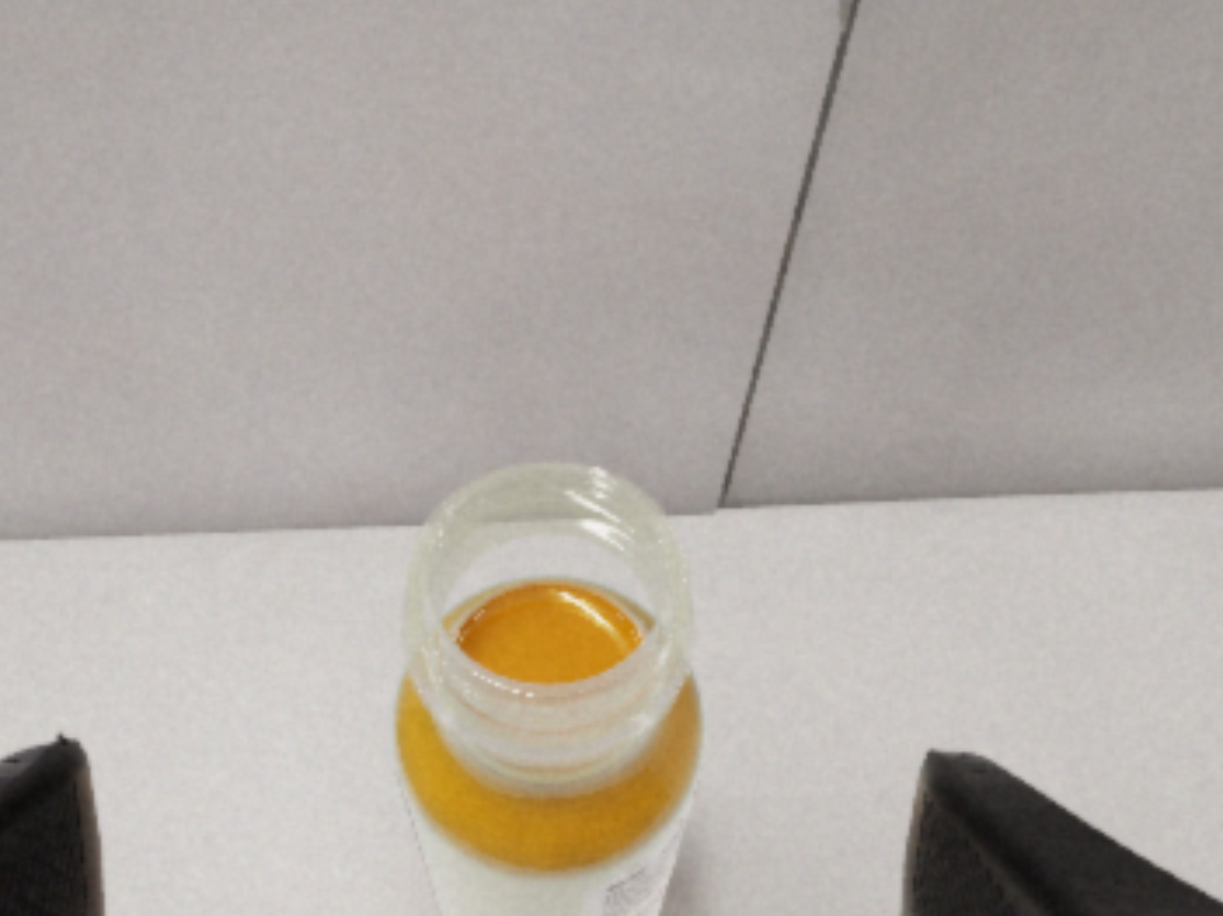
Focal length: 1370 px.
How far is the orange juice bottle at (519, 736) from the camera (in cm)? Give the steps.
Actual size ≈ 5.2 cm
Endpoints: (390, 736), (707, 736)
Apparent size = 707 − 390 = 317 px
Depth = focal length × actual size ÷ apparent size = 1370 × 5.2 ÷ 317 = 22.5 cm
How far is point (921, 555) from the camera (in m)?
0.390
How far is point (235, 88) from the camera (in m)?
0.245
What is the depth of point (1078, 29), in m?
0.244
